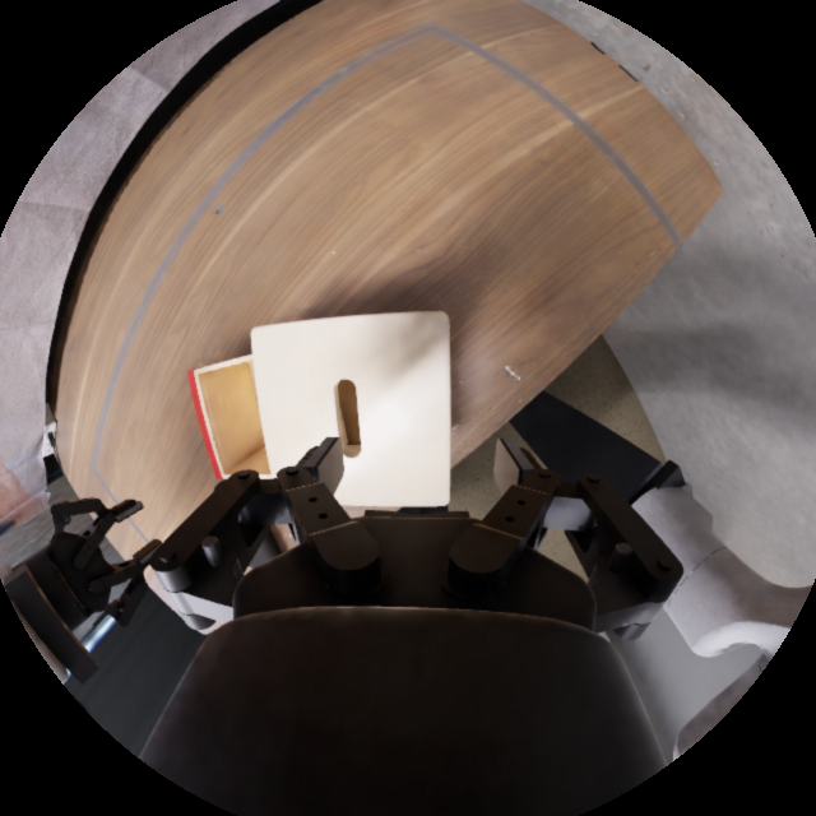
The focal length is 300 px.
<question>Report fingertip-to-light wooden box at [406, 435] range. A rough figure will do. Spell it out.</question>
<answer>seven centimetres</answer>
<question>Estimate the straight-line distance from the gripper tips to the spot at pixel [375, 256]. A rough figure will do. Spell it out.</question>
<answer>twenty-three centimetres</answer>
<question>Along the gripper's pointing direction, how far is the fingertip plane from the spot at pixel [460, 166]? A rough figure will do. Spell it out.</question>
<answer>eighteen centimetres</answer>
<question>if the hand moves 29 centimetres straight ahead, does it still fall short of the spot at pixel [547, 214]</question>
<answer>no</answer>
<question>Which way, and how far, should the hand shift sideways to be centered on the spot at pixel [460, 166]? A rough figure will do. Spell it out.</question>
<answer>four centimetres right</answer>
<question>In the wrist image, what vertical offset does the spot at pixel [460, 166] have from the end effector's pointing axis? A rough figure will do. Spell it out.</question>
<answer>twenty-five centimetres up</answer>
<question>How much should the hand move in the plane normal to the approach direction to point right at the spot at pixel [547, 214]? A rough figure will do. Spell it out.</question>
<answer>fourteen centimetres right / twenty centimetres up</answer>
